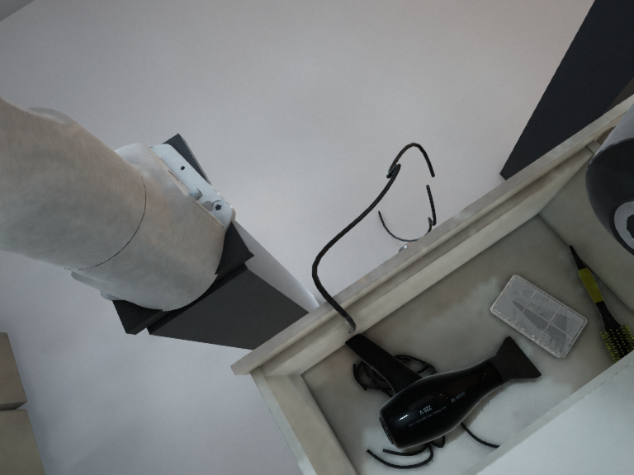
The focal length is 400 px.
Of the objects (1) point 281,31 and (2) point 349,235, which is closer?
(2) point 349,235

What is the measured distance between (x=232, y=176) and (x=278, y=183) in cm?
19.2

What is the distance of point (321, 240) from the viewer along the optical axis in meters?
1.421

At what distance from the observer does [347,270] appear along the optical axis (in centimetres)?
137.1

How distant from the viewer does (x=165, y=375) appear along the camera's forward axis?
1367mm

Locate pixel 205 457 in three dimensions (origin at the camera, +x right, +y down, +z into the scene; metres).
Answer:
(-0.348, 0.690, 1.263)

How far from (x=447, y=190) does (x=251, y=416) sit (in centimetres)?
99.3

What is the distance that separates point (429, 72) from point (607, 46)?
2.774ft

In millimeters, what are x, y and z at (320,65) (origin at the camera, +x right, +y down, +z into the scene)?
(15, -710, 1660)

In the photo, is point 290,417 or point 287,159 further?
point 287,159

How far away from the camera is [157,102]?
5.744 ft

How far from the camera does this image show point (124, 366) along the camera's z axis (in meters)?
1.403

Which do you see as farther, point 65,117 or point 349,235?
point 349,235

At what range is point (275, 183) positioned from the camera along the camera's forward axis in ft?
5.002

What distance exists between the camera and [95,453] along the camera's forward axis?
4.353ft

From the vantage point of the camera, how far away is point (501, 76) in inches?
59.05

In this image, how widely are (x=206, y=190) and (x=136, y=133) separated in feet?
4.678
